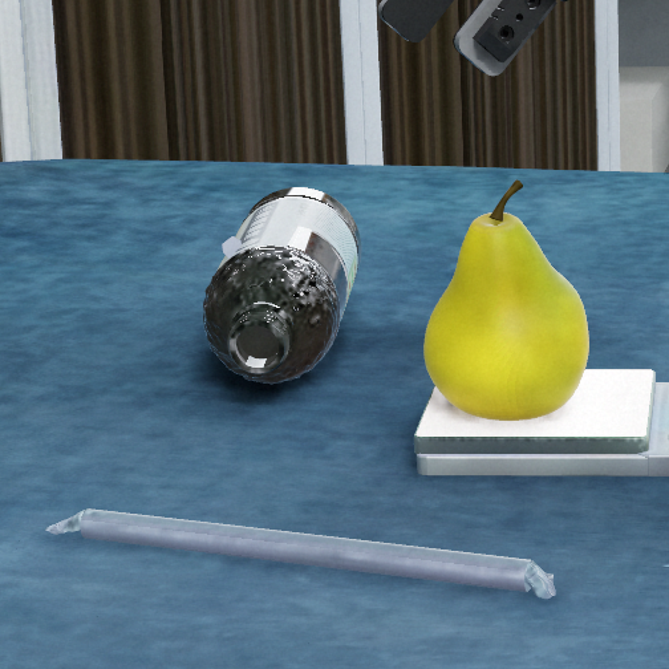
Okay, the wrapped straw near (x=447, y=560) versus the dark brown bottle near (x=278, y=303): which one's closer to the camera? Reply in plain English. Going with the wrapped straw.
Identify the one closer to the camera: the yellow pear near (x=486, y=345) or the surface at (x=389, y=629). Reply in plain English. The surface at (x=389, y=629) is in front.
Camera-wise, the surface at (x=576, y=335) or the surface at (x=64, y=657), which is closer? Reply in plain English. The surface at (x=64, y=657) is nearer the lens.
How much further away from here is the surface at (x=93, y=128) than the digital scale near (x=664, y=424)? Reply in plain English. It's 89.3 centimeters deeper.
